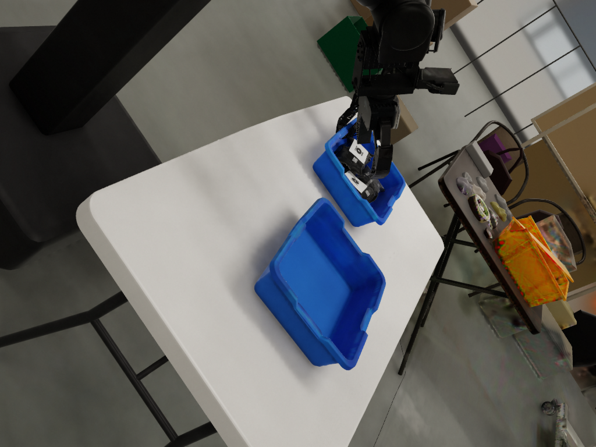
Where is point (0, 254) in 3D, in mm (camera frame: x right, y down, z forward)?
(-701, 73, 1324)

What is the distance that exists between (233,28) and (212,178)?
7.679 ft

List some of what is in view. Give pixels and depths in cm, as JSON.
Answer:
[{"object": "blue bin", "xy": [308, 282], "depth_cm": 112.9}, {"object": "black packet", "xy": [354, 163], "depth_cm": 146.6}, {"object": "orange bin", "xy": [518, 236], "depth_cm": 226.5}, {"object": "side table", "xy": [457, 204], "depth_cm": 224.7}, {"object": "light grey box", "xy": [478, 158], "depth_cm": 276.3}]

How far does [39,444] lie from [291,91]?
2.467m

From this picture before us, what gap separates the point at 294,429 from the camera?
904 mm

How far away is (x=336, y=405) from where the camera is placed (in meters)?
1.017

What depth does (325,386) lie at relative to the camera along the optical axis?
1016 millimetres

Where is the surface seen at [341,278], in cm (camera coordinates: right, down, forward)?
(9.5, 12.1, 123.3)

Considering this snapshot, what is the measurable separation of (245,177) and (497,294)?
1.662 metres

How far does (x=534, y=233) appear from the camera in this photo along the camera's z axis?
95.61 inches

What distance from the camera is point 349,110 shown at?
146.2cm

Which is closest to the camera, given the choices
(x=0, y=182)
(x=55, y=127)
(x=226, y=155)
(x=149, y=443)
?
(x=226, y=155)

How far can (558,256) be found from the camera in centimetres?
260.6

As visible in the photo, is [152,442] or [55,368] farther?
[152,442]

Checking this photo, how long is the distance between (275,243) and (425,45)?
1.573 ft

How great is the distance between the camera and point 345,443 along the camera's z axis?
986 mm

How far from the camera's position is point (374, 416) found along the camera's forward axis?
8.004 feet

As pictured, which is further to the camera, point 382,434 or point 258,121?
point 258,121
